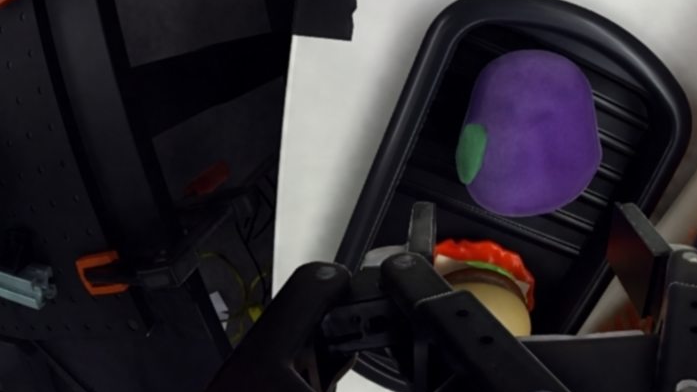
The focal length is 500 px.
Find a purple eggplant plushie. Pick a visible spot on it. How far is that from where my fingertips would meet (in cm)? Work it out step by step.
Where the fingertips would meet: at (520, 222), depth: about 16.8 cm
Purple eggplant plushie: at (548, 142), depth: about 20.9 cm
Ahead = object depth - fingertip depth = 20.9 - 16.8 = 4.1 cm
Right of the fingertips: about 2.1 cm
Down from the fingertips: about -3.0 cm
Total distance = sqrt(ahead^2 + right^2 + down^2) = sqrt(4.1^2 + 2.1^2 + (-3.0)^2) = 5.5 cm
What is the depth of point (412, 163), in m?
0.28
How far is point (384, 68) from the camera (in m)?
0.27
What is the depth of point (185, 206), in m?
0.36
